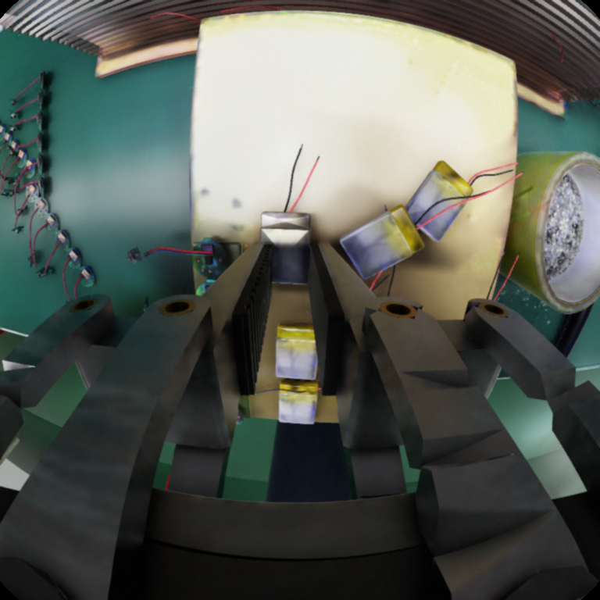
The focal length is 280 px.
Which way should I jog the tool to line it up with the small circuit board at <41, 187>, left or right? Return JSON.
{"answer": "left"}

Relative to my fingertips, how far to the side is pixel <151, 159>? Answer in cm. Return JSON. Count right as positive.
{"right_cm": -8.3}

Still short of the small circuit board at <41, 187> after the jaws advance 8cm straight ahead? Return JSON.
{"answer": false}

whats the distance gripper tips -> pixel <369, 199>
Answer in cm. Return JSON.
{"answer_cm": 4.3}

